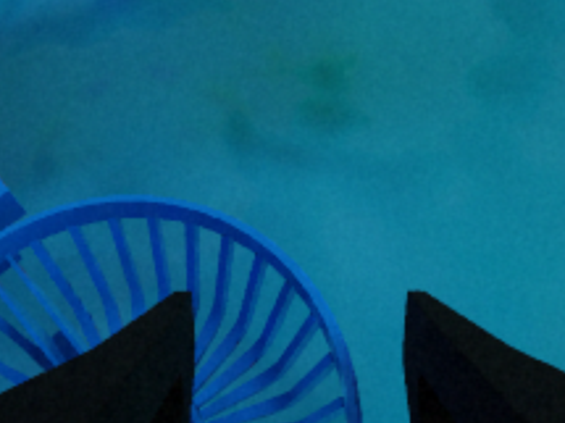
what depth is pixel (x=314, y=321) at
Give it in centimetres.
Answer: about 14.1 centimetres
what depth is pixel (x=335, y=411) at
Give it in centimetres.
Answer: about 13.7 centimetres
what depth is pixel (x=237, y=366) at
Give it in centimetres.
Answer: about 16.3 centimetres
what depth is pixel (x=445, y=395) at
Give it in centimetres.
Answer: about 10.0 centimetres
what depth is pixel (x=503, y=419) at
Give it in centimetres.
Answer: about 7.7 centimetres
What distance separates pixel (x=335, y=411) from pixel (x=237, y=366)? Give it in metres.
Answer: about 0.032 metres
